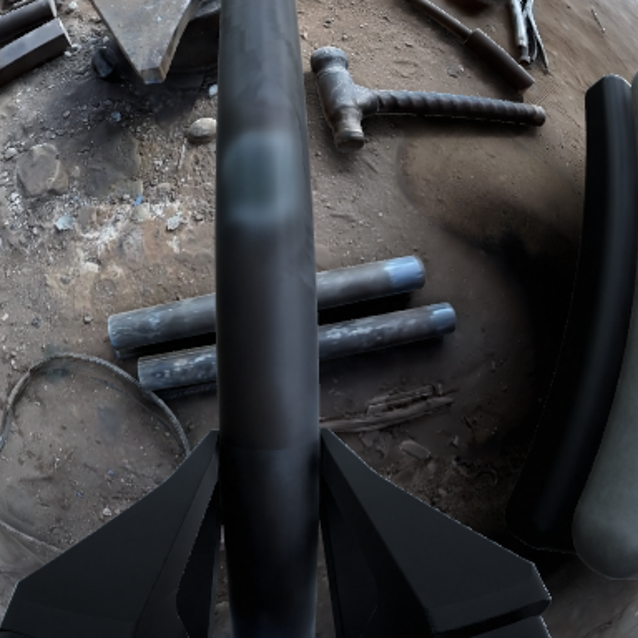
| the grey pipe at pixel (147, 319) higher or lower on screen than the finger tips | higher |
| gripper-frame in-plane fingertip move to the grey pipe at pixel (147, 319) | left 4 in, down 2 in |
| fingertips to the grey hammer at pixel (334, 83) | 13 in |
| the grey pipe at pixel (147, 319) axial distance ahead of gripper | 7 in |
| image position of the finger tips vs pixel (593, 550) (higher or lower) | higher |
